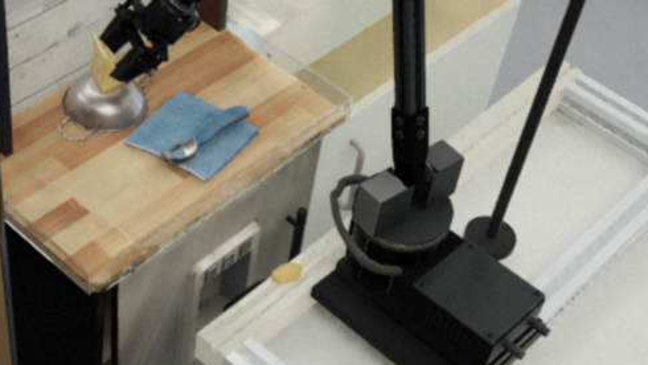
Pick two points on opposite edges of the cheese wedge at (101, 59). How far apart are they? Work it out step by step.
True size ≈ 5.9 cm
Edge pixels: (92, 38), (115, 89)
Size in the image = sqrt((115 - 92)^2 + (89 - 38)^2) = 56 px
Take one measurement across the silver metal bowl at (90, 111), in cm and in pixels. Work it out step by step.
True size ≈ 9.6 cm
Edge pixels: (62, 105), (148, 110)
Size in the image = sqrt((148 - 62)^2 + (110 - 105)^2) = 86 px
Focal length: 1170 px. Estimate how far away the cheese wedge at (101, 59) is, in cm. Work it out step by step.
Depth = focal length * true size / size in the image = 1170 * 5.9 / 56 = 123.3 cm
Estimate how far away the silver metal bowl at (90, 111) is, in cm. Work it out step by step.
Depth = focal length * true size / size in the image = 1170 * 9.6 / 86 = 130.6 cm
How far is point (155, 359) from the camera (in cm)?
140.4
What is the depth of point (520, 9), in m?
2.361
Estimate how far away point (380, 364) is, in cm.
118.6
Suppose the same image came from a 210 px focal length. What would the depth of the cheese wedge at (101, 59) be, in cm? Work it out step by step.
Depth = focal length * true size / size in the image = 210 * 5.9 / 56 = 22.1 cm
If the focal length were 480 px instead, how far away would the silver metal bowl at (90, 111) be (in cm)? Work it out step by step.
Depth = focal length * true size / size in the image = 480 * 9.6 / 86 = 53.6 cm
